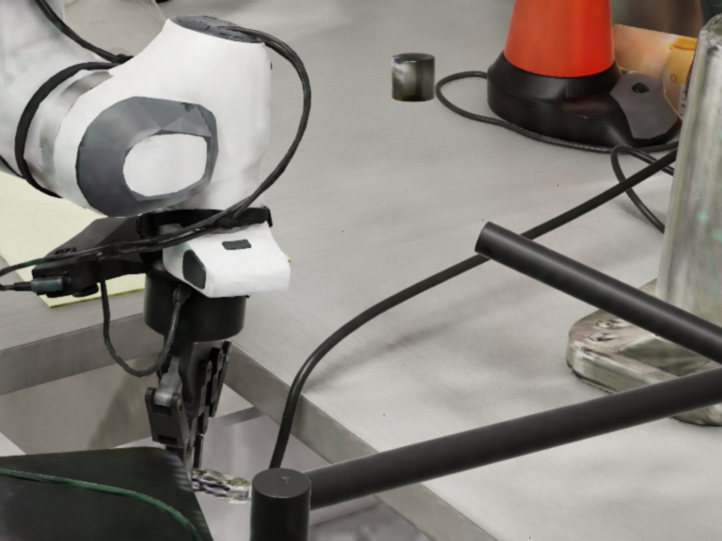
| point <481, 96> observed depth (m) | 2.94 |
| the black power cable located at <284, 439> camera depth (m) | 2.41 |
| sensor-to-point <187, 313> distance (m) | 2.31 |
| camera range to point <703, 535> (m) | 2.26 |
| depth order point <305, 30> vs point <705, 317> - farther | point <305, 30> |
| distance from camera to point <23, 243> (m) | 2.62 |
| range to point <488, 176> (m) | 2.78 |
